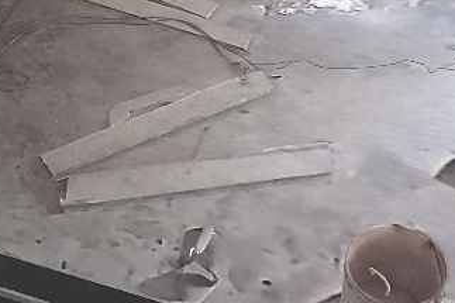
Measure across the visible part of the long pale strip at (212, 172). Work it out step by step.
Physical size ≈ 85.8 cm
Endpoints: (66, 192), (329, 157)
Size in the image = √((329 − 66)² + (192 − 157)²) = 265 px
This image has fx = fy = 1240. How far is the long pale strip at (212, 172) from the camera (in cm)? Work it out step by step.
Distance = focal length × physical size ÷ size in the image = 1240 × 85.8 ÷ 265 = 401.5 cm
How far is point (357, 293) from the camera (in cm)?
339.7
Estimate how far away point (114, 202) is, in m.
3.907
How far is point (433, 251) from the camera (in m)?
3.511
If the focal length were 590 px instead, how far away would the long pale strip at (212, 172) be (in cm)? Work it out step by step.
Distance = focal length × physical size ÷ size in the image = 590 × 85.8 ÷ 265 = 191.0 cm
